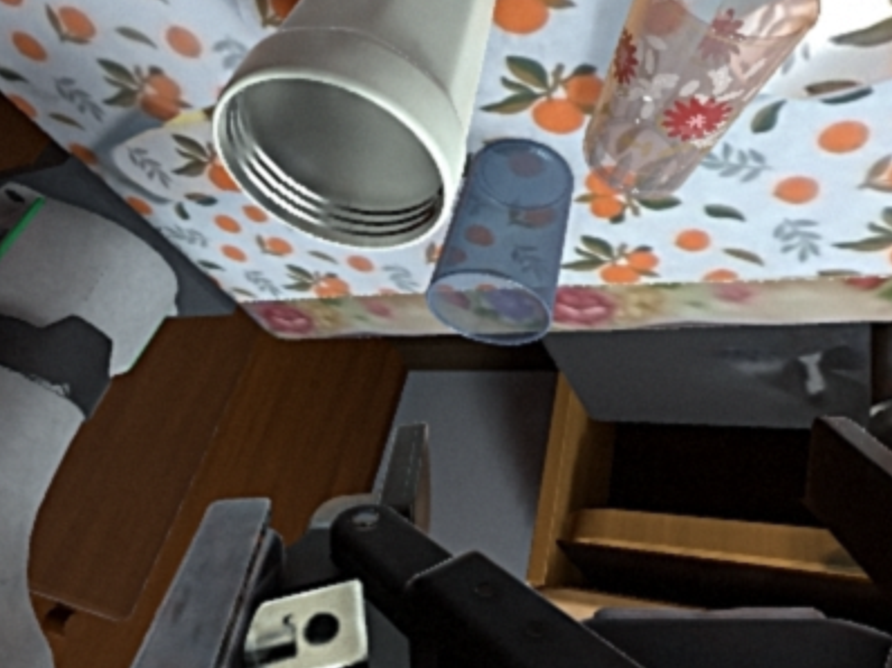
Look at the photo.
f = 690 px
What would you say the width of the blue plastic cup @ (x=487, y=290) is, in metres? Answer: The width across the blue plastic cup @ (x=487, y=290) works out to 0.061 m.
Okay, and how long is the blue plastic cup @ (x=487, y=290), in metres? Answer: Measured along its longest side, the blue plastic cup @ (x=487, y=290) is about 0.114 m.
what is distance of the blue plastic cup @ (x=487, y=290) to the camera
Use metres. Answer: The depth of the blue plastic cup @ (x=487, y=290) is 0.408 m.
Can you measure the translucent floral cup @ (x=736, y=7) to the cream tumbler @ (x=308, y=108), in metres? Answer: The translucent floral cup @ (x=736, y=7) and the cream tumbler @ (x=308, y=108) are 0.186 m apart.
